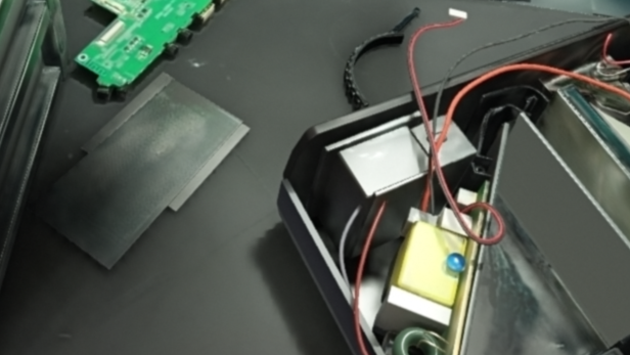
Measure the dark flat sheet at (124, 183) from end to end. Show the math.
Actual span ≈ 9.8 cm
Endpoints: (72, 242), (203, 97)
Span in the image = √((203 − 72)² + (242 − 97)²) = 195 px
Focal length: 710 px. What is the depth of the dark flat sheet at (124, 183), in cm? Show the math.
Distance from the camera = focal length × actual span / span in the image = 710 × 9.8 / 195 = 35.7 cm
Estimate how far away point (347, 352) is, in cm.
29.6
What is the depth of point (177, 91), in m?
0.369
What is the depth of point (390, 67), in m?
0.398
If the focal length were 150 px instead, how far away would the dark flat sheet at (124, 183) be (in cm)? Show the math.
Distance from the camera = focal length × actual span / span in the image = 150 × 9.8 / 195 = 7.5 cm
